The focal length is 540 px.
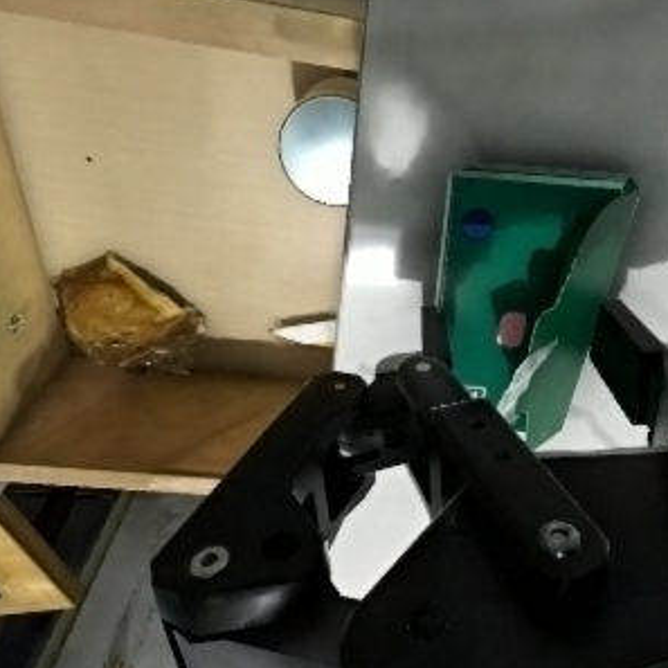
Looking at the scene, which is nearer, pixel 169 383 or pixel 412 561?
pixel 412 561

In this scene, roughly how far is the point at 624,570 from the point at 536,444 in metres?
0.107

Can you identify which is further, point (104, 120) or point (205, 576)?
point (104, 120)

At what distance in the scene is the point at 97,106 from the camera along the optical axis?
0.338m

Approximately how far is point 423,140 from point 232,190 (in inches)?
9.43

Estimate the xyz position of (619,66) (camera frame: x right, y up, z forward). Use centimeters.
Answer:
(7.0, 6.6, 12.1)

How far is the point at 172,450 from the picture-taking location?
383 millimetres

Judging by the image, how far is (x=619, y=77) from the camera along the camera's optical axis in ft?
0.401

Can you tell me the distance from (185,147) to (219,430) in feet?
0.619

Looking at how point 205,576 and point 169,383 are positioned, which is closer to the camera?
point 205,576

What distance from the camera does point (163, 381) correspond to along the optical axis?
0.437 m

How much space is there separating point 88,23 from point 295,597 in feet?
0.721

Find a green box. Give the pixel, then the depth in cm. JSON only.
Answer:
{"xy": [491, 280], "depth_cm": 14.4}

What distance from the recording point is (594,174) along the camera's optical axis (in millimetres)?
133

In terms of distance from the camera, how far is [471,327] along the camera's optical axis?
15.4 centimetres

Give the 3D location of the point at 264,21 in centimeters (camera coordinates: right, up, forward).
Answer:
(-2.3, 11.5, 20.5)

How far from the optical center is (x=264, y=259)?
38.5 centimetres

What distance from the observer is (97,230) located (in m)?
0.387
